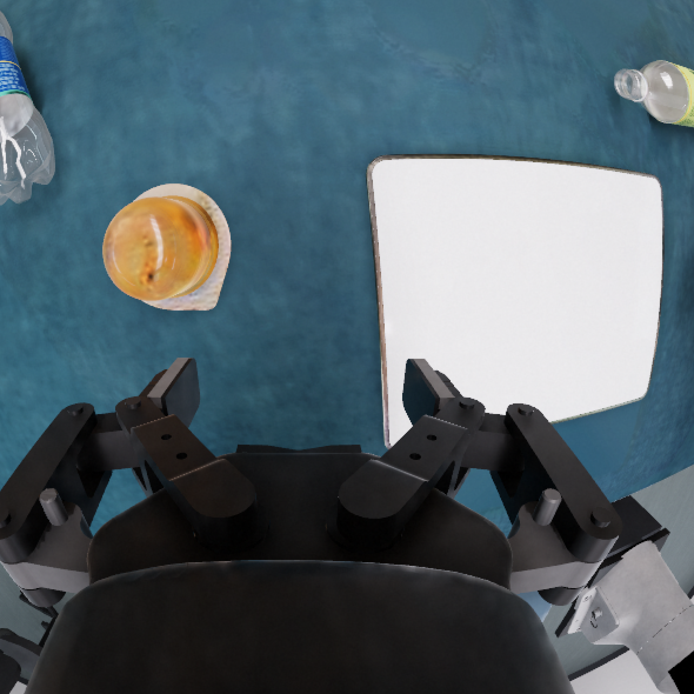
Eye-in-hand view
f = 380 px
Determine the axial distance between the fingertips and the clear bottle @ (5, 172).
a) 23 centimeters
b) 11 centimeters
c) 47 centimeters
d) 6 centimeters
d) 6 centimeters
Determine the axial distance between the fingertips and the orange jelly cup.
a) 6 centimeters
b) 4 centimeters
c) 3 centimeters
a) 6 centimeters
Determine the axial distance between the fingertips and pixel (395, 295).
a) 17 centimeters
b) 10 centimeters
b) 10 centimeters
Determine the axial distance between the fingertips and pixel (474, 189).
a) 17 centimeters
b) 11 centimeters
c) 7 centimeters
b) 11 centimeters
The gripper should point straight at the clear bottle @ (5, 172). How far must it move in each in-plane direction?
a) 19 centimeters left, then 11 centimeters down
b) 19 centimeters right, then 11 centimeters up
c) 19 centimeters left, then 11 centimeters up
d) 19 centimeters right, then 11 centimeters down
c) 19 centimeters left, then 11 centimeters up
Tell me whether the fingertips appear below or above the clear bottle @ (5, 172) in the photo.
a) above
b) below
b) below
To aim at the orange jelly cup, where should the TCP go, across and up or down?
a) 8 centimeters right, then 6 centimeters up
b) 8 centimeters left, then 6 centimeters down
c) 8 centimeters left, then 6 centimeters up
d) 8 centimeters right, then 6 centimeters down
c) 8 centimeters left, then 6 centimeters up
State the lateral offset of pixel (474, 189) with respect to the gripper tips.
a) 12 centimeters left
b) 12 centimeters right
b) 12 centimeters right
